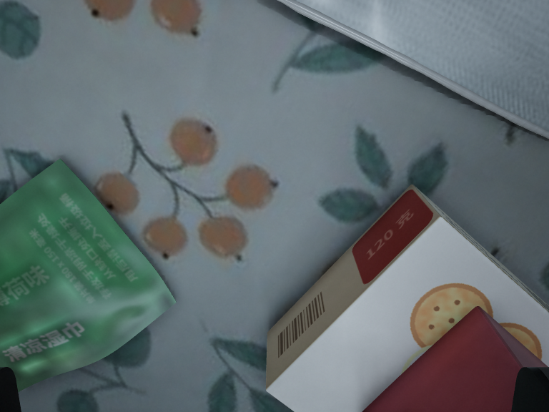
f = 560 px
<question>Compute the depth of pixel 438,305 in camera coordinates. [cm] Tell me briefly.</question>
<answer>21.2 cm from the camera.</answer>
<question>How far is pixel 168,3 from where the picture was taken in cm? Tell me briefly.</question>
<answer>It's roughly 22.3 cm from the lens.</answer>
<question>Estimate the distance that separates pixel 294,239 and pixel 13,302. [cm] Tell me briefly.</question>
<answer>It comes to 13.1 cm.</answer>
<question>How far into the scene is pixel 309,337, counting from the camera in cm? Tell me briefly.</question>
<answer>Estimated at 22.3 cm.</answer>
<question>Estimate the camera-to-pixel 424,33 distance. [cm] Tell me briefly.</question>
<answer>It's about 22.2 cm away.</answer>
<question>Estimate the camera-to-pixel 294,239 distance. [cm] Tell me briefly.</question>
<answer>25.4 cm.</answer>
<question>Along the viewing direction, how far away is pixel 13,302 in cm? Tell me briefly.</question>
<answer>25.2 cm, roughly.</answer>
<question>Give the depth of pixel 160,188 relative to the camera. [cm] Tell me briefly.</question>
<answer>The depth is 24.7 cm.</answer>
